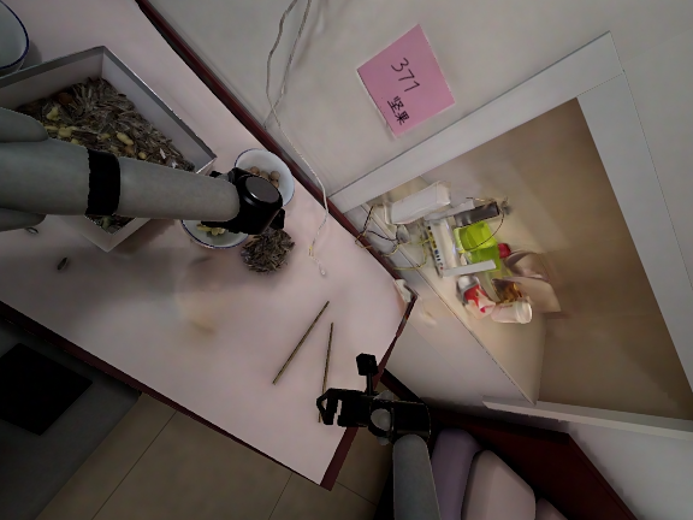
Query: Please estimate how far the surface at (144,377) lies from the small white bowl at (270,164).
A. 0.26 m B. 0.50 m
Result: B
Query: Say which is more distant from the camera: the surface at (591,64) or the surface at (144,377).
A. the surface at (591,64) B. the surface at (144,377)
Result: B
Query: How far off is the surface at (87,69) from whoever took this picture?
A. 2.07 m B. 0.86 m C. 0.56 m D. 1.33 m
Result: C
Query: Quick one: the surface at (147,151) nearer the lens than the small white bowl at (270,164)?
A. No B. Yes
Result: B
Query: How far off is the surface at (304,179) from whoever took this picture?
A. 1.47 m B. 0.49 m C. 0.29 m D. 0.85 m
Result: D
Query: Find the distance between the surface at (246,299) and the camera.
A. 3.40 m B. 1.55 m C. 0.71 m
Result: C
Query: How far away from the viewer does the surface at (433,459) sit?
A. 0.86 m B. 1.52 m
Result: B
